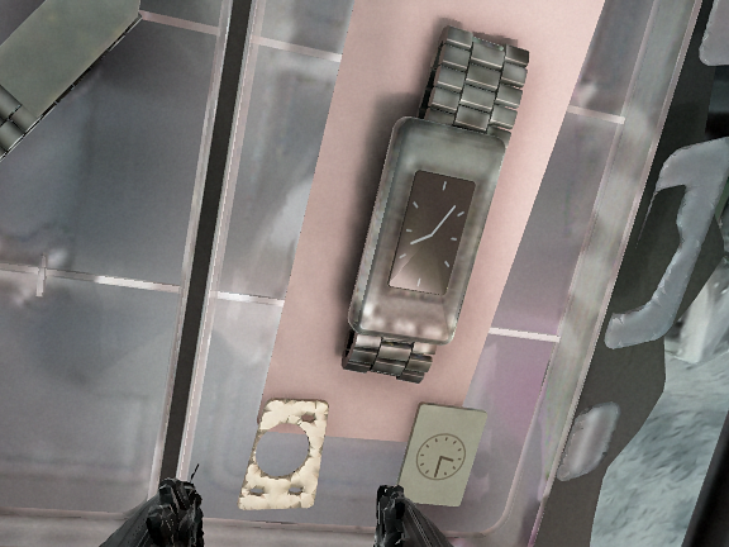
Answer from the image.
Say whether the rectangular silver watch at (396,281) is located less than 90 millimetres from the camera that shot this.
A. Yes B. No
B. No

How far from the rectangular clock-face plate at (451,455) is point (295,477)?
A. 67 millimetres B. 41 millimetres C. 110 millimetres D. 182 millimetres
B. 41 millimetres

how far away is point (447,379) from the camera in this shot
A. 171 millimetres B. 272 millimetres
A. 171 millimetres

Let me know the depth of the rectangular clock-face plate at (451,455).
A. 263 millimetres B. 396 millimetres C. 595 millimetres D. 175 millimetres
D. 175 millimetres

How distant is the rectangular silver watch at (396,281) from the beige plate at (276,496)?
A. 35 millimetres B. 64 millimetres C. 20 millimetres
B. 64 millimetres

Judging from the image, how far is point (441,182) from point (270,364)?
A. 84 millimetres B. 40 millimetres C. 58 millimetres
C. 58 millimetres

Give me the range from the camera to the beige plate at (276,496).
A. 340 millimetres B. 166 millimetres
B. 166 millimetres

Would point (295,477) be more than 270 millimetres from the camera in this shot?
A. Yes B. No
B. No

